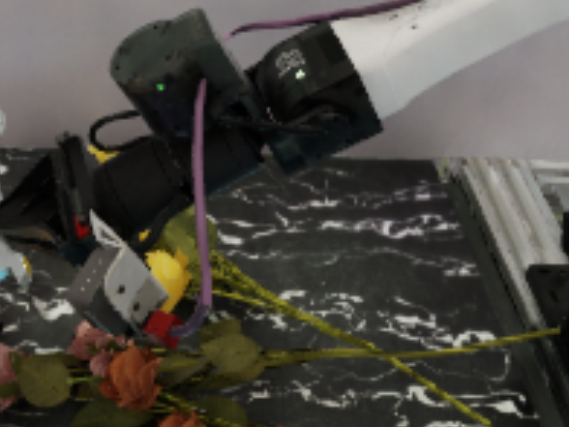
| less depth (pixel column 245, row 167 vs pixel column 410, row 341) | pixel column 245, row 167 |
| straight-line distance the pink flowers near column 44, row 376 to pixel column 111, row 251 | 22.8 cm |
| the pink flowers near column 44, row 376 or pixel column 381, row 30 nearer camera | pixel column 381, row 30 |
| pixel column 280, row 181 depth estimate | 115.3 cm |
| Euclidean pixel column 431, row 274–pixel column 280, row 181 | 19.2 cm |
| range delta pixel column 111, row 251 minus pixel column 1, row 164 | -42.6 cm |
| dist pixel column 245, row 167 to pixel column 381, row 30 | 12.9 cm |
